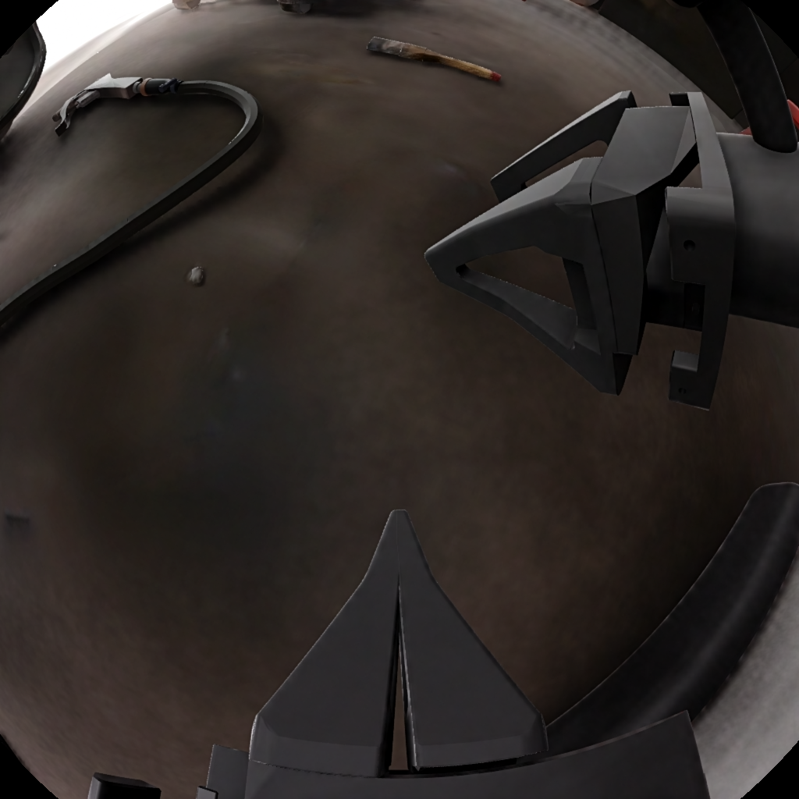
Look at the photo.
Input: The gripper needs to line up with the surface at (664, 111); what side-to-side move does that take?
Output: 77 millimeters to the right
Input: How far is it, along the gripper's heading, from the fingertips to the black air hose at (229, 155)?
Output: 187 millimeters
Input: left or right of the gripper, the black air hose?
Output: left
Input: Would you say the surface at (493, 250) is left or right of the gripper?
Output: right
